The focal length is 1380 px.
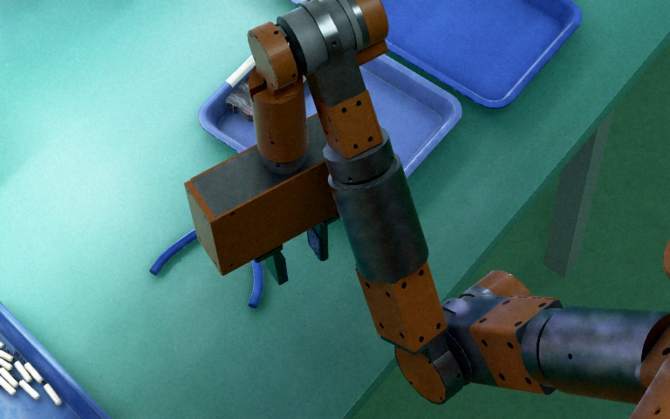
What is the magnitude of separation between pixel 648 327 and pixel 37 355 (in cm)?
59.6

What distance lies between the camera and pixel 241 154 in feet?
3.57

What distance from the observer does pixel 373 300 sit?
1095 mm

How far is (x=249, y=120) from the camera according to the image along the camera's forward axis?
55.61 inches

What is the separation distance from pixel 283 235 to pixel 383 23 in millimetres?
232

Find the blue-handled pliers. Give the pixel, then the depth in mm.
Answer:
[168, 256], 1329 mm

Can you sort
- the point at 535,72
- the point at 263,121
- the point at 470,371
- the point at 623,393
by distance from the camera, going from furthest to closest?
1. the point at 535,72
2. the point at 470,371
3. the point at 263,121
4. the point at 623,393

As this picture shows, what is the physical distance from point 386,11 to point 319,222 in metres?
0.41

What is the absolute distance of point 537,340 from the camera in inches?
40.15

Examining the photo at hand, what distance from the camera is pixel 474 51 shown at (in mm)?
1453

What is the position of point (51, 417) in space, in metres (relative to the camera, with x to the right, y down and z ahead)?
(-0.257, 0.189, 1.252)

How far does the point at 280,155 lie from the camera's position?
1048 mm

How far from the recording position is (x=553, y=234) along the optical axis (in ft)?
6.88

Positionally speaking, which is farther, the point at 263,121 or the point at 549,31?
the point at 549,31

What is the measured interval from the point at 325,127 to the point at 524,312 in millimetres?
210

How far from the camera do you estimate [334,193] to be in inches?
40.72

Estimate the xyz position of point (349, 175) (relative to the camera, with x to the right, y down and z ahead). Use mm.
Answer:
(11, -25, 1015)

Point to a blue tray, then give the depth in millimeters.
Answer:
(60, 377), 1253 millimeters

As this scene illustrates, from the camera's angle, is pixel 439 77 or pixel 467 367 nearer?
pixel 467 367
